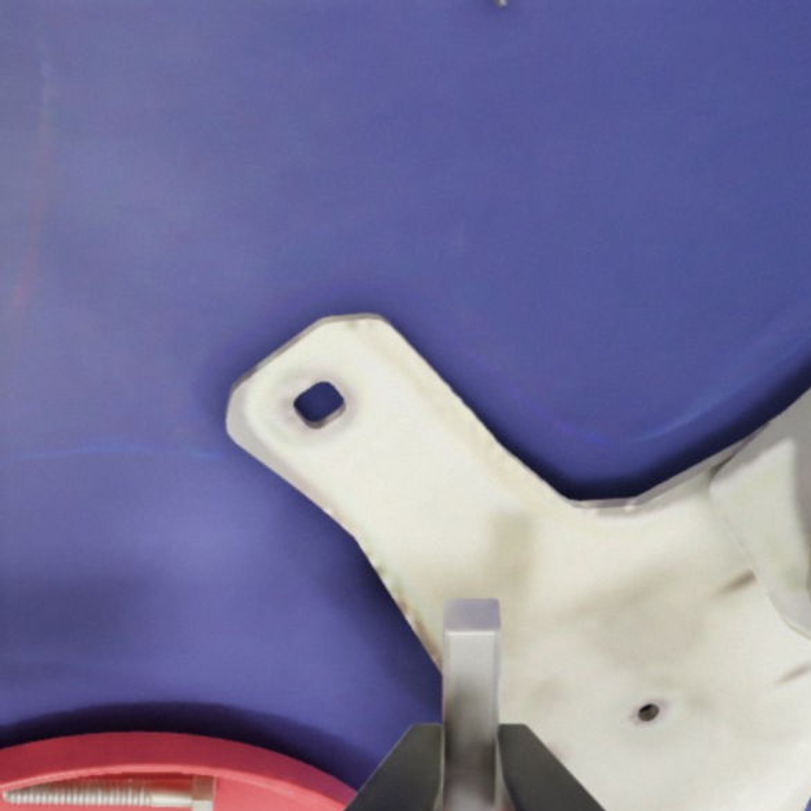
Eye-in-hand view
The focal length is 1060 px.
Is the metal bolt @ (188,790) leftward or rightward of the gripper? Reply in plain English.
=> The side of the gripper that the metal bolt @ (188,790) is on is the left.
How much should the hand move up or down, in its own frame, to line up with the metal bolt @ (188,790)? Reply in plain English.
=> For the arm to point straight at the metal bolt @ (188,790), its up/down shift in the end effector's frame is 0.037 m down.
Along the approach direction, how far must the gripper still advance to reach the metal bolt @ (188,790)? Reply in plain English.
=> Along the gripper's pointing direction, the metal bolt @ (188,790) lies ahead of the fingertips by 0.029 m.
